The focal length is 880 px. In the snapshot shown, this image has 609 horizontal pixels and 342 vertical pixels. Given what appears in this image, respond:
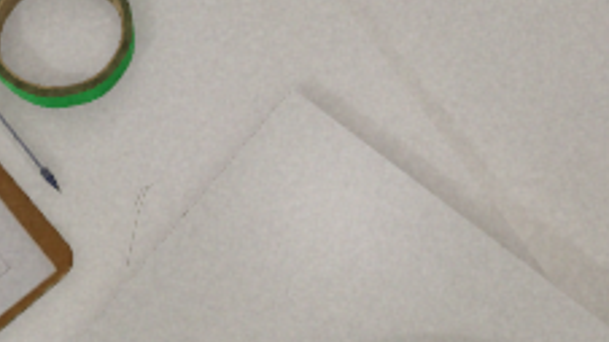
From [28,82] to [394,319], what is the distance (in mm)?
248

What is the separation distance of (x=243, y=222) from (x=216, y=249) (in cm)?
2.1

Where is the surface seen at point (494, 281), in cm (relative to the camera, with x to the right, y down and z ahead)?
(10.5, 6.1, 50.0)

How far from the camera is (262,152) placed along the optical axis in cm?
50.6

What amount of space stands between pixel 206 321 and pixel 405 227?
12.3 cm

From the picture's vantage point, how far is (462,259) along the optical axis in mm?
501

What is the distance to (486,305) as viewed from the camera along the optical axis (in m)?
0.496

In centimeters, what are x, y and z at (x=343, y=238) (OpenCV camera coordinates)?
(2.1, 3.7, 49.7)

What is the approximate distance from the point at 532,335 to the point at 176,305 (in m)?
0.194

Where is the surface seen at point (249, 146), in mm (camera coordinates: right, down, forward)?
(-32, -14, 506)

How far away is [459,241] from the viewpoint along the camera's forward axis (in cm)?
50.4

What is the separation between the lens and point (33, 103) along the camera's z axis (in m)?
0.515

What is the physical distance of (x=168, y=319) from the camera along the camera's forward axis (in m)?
0.475

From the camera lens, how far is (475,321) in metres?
0.493

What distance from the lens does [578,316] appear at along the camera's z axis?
0.500 meters

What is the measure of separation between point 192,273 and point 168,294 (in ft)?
0.057

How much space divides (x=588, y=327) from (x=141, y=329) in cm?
24.4

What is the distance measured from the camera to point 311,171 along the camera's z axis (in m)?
0.506
